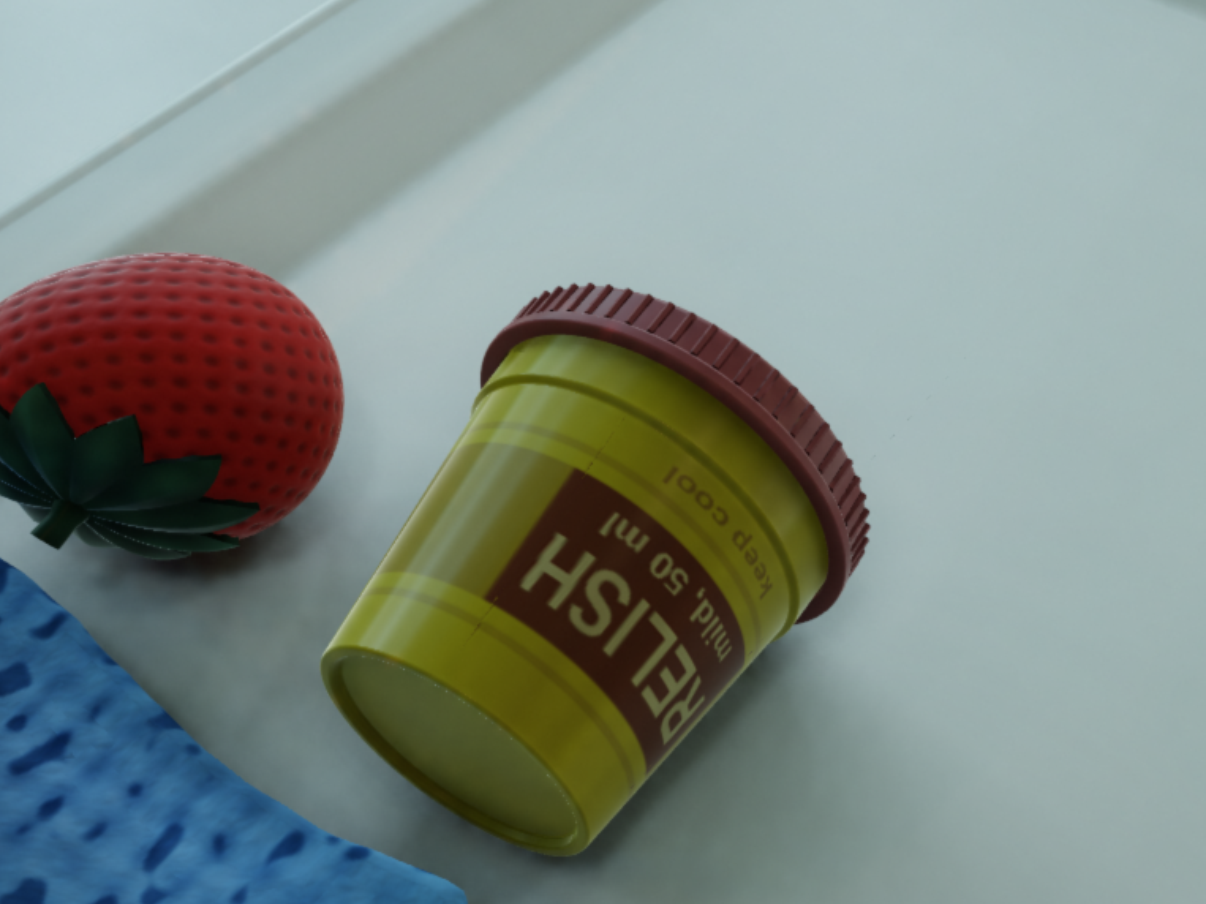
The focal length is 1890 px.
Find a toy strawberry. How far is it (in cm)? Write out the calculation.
Pixel: (109, 395)
Edges: (143, 252), (143, 557)
Size in the image = 557 - 252 = 305 px
Physical size ≈ 3.8 cm
Distance = focal length * physical size / size in the image = 1890 * 3.8 / 305 = 23.5 cm
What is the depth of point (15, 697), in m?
0.21
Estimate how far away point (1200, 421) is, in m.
0.28
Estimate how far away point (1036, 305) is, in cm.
29.2
